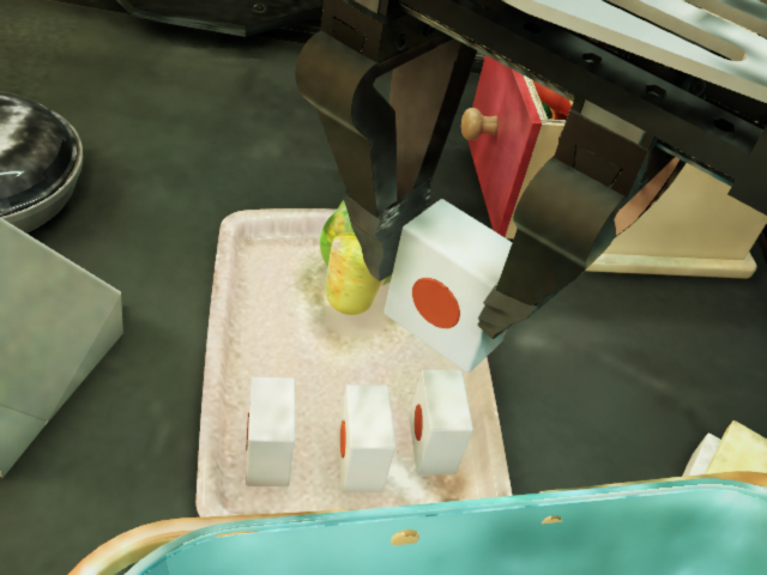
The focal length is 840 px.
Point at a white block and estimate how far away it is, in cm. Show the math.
Pixel: (367, 455)
Edges: (366, 384), (366, 492)
Apparent span = 492 - 384 = 108 px
Actual span ≈ 5.1 cm
Distance from the camera = focal length * actual span / apparent span = 840 * 5.1 / 108 = 39.7 cm
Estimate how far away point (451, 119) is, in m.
0.244
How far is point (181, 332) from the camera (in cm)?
45.4
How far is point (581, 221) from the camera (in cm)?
18.0
